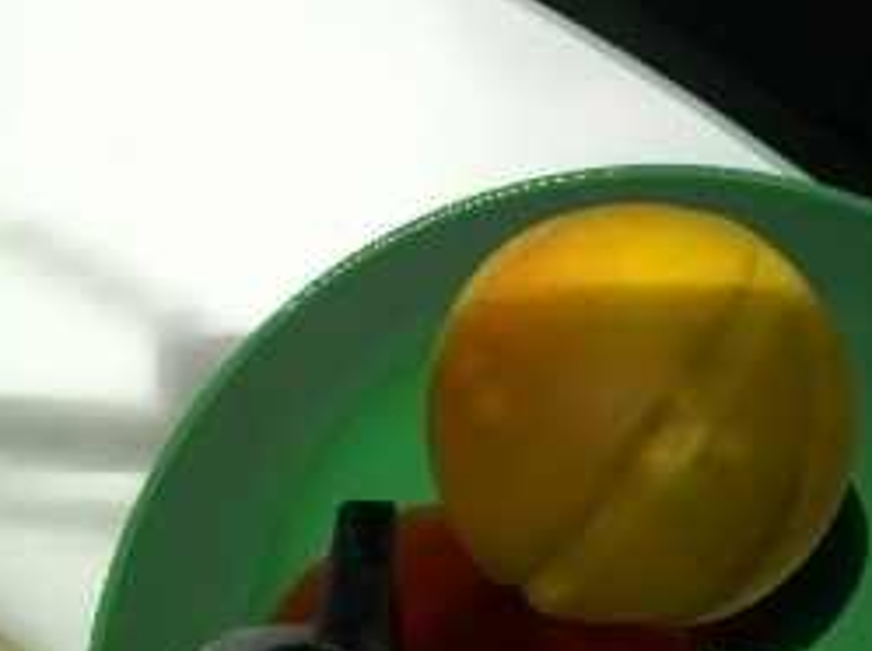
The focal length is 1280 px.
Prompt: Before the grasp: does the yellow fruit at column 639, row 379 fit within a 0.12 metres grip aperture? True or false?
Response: true

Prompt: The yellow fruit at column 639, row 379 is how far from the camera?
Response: 0.158 metres

